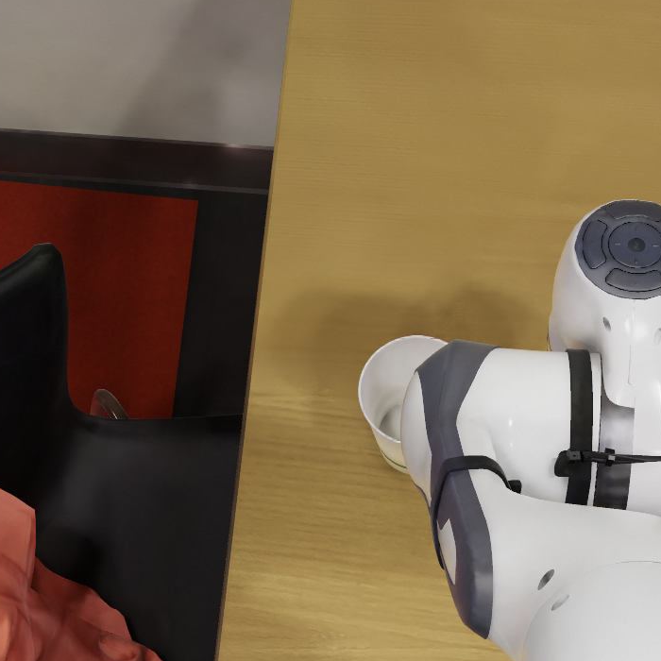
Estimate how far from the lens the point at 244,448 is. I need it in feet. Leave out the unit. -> 5.4
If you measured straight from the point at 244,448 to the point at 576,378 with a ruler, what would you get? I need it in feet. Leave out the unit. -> 1.6
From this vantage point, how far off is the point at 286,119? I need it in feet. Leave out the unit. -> 5.8
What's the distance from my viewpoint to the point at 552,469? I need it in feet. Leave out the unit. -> 4.0
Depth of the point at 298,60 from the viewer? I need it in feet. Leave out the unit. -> 5.9
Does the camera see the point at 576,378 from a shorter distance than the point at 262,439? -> yes
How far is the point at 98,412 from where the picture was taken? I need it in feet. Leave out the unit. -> 6.6
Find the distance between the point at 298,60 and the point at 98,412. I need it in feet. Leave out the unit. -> 1.4
